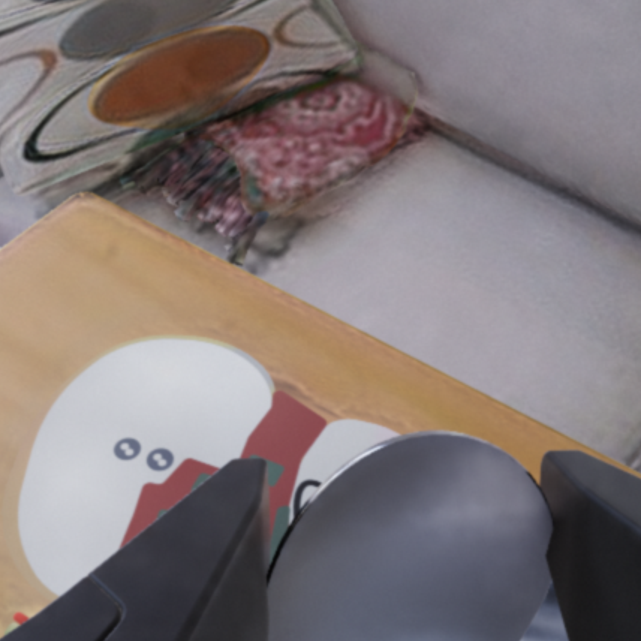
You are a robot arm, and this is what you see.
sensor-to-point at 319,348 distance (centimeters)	29.7
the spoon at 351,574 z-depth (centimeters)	10.8
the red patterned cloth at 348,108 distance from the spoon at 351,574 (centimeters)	114.5
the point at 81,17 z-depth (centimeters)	106.6
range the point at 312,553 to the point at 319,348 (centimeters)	19.7
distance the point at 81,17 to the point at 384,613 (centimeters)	106.6
